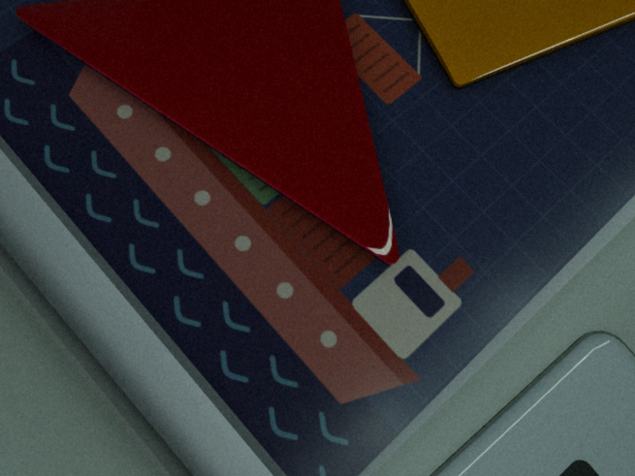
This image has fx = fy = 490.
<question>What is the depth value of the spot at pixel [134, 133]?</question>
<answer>Looks like 9.1cm.</answer>
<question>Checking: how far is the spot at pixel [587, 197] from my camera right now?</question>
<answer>Looks like 9.2cm.</answer>
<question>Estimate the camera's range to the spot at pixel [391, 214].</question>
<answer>About 8.8cm from the camera.</answer>
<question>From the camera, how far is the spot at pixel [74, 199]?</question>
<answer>About 8.6cm.</answer>
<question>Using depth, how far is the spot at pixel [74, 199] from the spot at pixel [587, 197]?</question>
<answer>My estimate is 9.3cm.</answer>
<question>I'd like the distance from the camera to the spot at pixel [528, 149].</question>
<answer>It's roughly 9.4cm from the lens.</answer>
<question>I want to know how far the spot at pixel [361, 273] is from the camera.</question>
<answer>Approximately 8.4cm.</answer>
